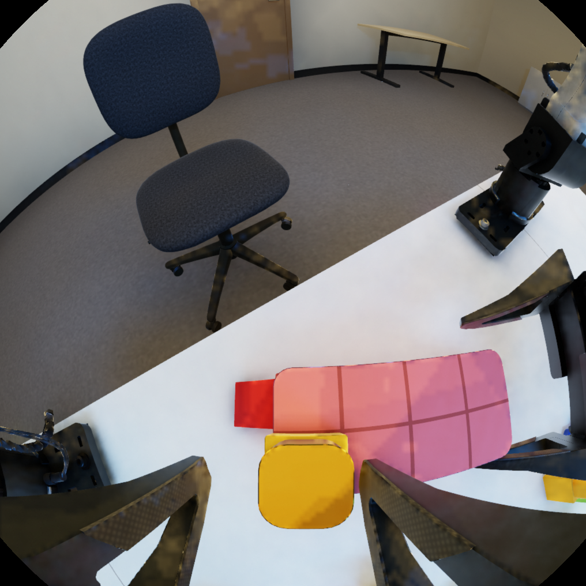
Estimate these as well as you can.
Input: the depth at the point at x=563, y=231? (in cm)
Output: approx. 24.9 cm
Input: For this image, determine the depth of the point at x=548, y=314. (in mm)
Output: approx. 123 mm
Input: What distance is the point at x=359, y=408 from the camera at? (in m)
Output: approx. 0.105 m
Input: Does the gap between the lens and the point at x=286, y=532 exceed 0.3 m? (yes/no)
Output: no
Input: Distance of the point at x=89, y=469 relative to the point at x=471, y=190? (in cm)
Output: approx. 51.8 cm
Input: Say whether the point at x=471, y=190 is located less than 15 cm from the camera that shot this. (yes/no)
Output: no
